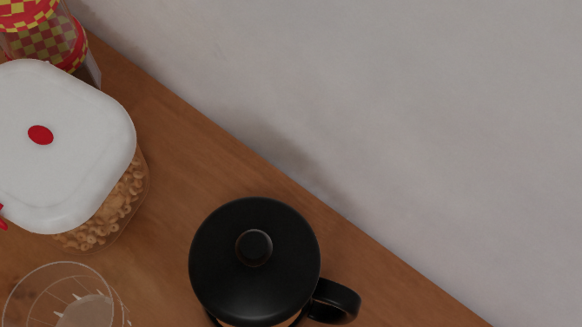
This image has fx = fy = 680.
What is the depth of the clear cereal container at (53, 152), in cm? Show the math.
Physical size ≈ 14.3 cm
Edges: (3, 229), (88, 84)
Apparent size = sqrt((88 - 3)^2 + (229 - 84)^2) = 168 px
Depth = focal length * physical size / apparent size = 680 * 14.3 / 168 = 57.9 cm
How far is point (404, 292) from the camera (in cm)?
69.8
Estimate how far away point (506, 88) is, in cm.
35.8
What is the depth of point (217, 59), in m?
0.596
